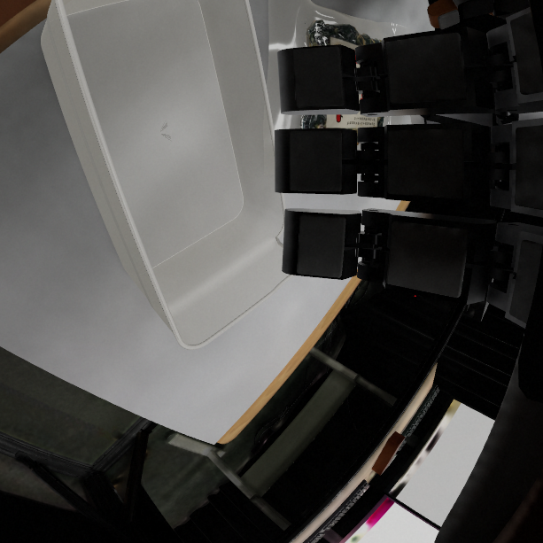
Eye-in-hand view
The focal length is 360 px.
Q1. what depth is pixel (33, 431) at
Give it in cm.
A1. Roughly 97.1cm.

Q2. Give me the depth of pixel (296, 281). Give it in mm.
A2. Roughly 456mm.

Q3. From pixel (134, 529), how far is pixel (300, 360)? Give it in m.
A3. Roughly 1.087m.

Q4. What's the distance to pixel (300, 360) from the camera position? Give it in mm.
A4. Roughly 604mm.

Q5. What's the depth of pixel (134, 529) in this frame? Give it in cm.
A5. Roughly 106.5cm.

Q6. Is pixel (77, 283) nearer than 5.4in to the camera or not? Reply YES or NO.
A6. NO.

